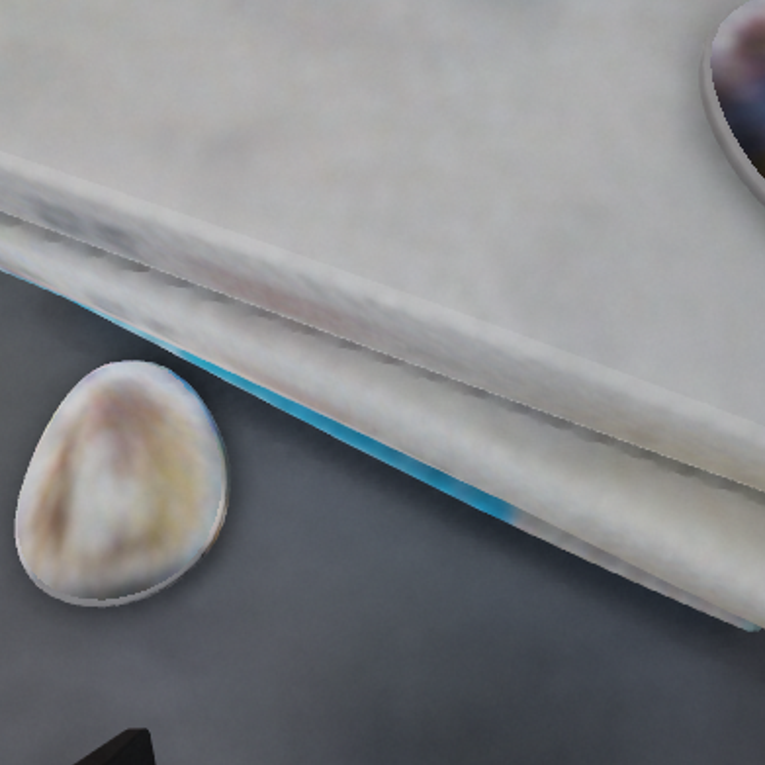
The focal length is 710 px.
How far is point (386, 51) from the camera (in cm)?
14.8
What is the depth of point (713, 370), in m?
0.129
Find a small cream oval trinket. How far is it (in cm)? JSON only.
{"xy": [151, 474], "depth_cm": 19.5}
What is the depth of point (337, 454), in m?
0.201
